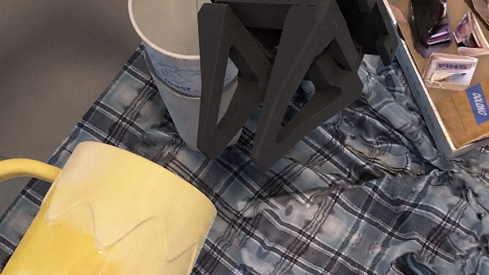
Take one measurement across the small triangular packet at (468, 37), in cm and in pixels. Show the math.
Actual size ≈ 3.0 cm
Opposite edges: (456, 43), (481, 31)
Apparent size = √((481 - 456)² + (43 - 31)²) = 28 px
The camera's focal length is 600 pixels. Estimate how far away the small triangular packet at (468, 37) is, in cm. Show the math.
Distance from the camera = focal length × actual size / apparent size = 600 × 3.0 / 28 = 64.3 cm
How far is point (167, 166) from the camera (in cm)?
62.5
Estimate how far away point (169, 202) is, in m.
0.286
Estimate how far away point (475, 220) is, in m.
0.594
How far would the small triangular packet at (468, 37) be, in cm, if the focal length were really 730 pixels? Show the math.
Distance from the camera = focal length × actual size / apparent size = 730 × 3.0 / 28 = 78.2 cm
